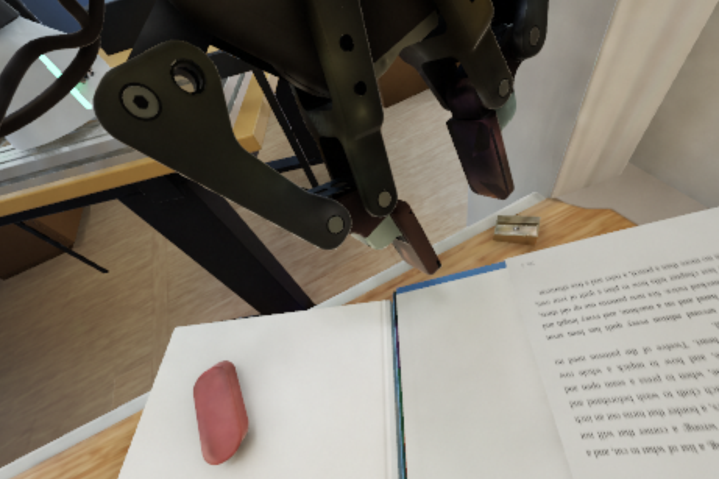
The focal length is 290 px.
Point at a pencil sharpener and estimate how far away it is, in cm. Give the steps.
Location: (520, 227)
Opposite edges: (496, 226), (537, 231)
Span in pixels = √((537 - 496)² + (231 - 226)²) = 41 px
Real span ≈ 2.9 cm
Depth = focal length × real span / span in pixels = 290 × 2.9 / 41 = 20.5 cm
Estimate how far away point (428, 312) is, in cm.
16.3
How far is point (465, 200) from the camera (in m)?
1.255
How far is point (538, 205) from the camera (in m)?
0.236
